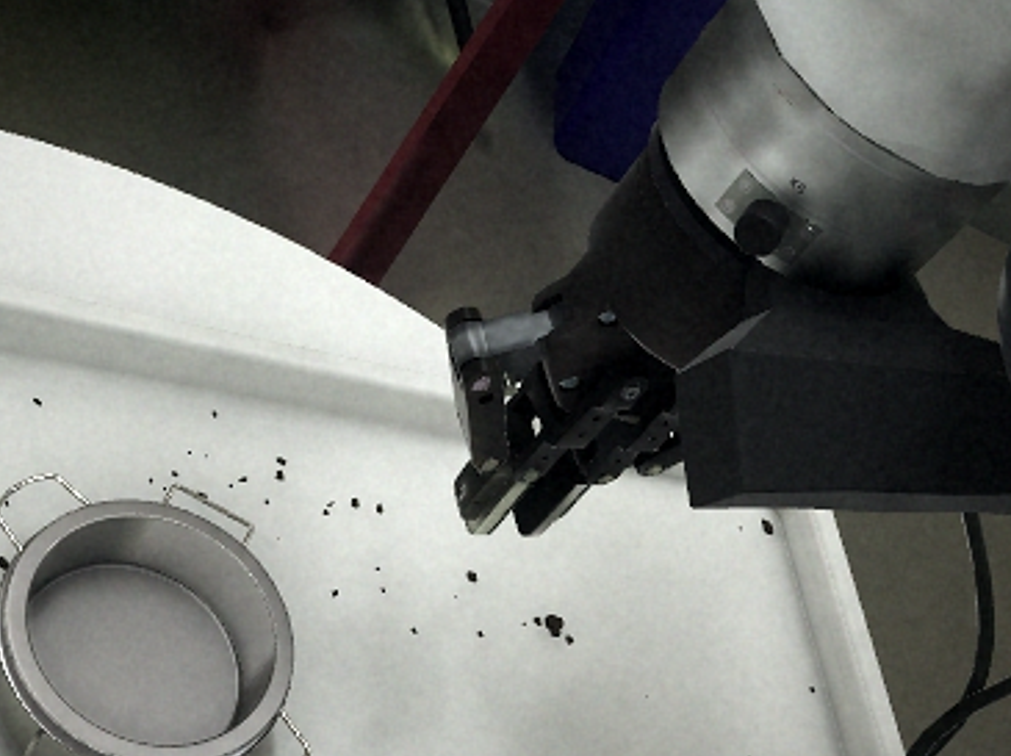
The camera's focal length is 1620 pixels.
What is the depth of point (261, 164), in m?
1.846
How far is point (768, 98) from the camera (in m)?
0.403
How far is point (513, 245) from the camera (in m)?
1.970
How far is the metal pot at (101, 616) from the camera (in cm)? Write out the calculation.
Physical span ≈ 9.8 cm
Opposite edges: (5, 592), (293, 675)
Apparent span = √((293 − 5)² + (675 − 592)²) = 300 px
Depth = focal length × physical span ÷ apparent span = 1620 × 9.8 ÷ 300 = 52.9 cm
